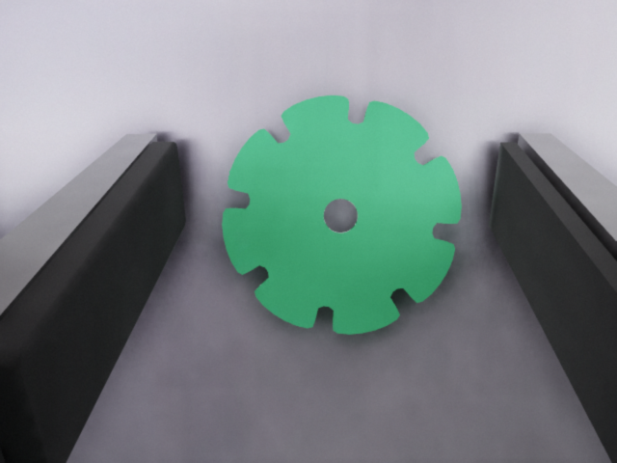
Work out how far the green snowflake block near x=372, y=169 is from the camera's viewpoint.
(A) 132 mm
(B) 82 mm

B

closest to cam between the surface at x=398, y=191 and the surface at x=135, y=303?
(A) the surface at x=398, y=191
(B) the surface at x=135, y=303

B

Depth to the surface at x=422, y=273, please.
(A) 395 mm
(B) 140 mm
(C) 235 mm
(D) 83 mm

D

How far is the surface at x=453, y=211 from where the picture was taken?
(A) 52 mm
(B) 82 mm

B

What distance is the surface at x=424, y=174 from the camera at?
(A) 82 mm
(B) 46 mm

A

